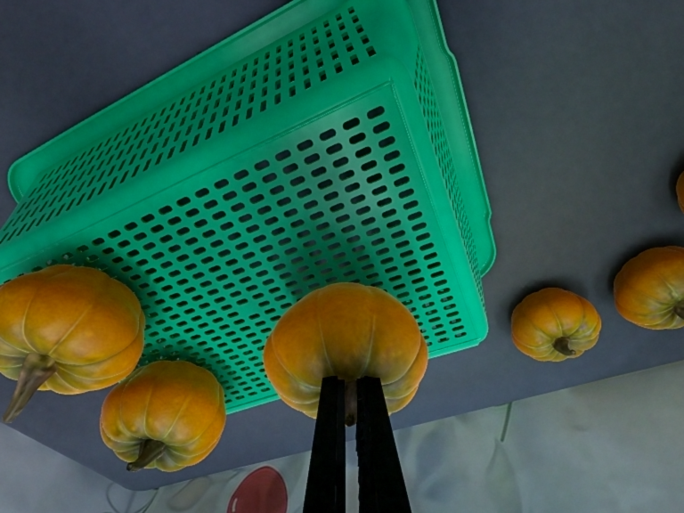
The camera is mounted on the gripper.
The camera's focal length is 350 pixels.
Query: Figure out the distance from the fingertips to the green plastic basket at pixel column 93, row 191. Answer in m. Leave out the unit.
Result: 0.185
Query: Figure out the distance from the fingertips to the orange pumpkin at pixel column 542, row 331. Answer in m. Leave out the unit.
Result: 0.247
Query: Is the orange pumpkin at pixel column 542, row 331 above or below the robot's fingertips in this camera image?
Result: above
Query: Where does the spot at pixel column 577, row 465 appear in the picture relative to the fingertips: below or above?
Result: below
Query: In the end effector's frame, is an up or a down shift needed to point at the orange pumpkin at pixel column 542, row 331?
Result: down
